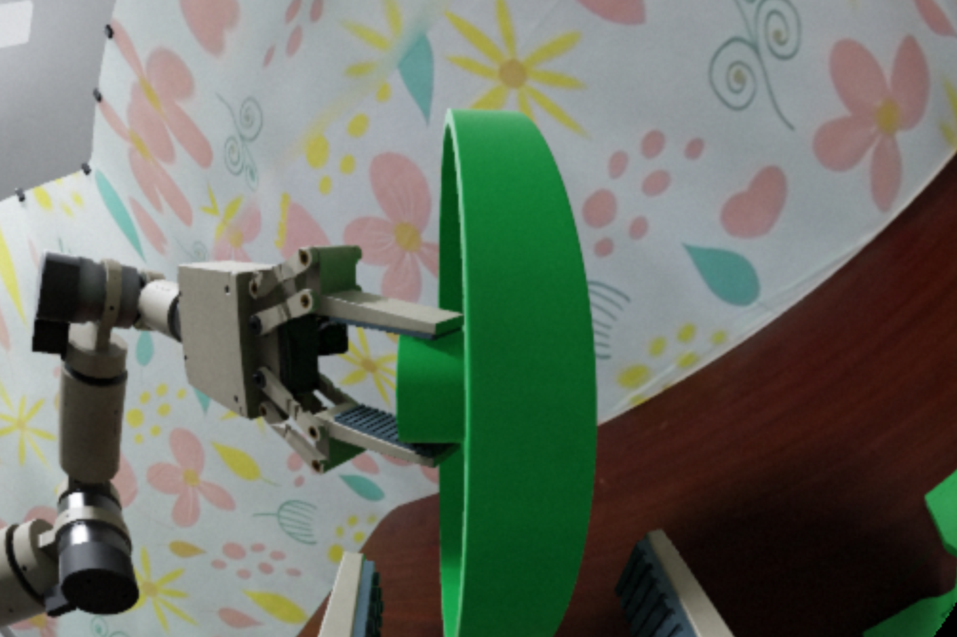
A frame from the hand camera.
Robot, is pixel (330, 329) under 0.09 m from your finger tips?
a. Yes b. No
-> b.
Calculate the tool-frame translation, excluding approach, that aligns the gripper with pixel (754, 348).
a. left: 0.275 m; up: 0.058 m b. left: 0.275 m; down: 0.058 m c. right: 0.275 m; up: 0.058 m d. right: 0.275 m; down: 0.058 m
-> d.
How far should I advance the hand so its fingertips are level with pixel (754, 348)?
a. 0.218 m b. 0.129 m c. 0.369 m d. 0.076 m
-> a.
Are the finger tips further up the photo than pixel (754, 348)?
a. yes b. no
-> b.
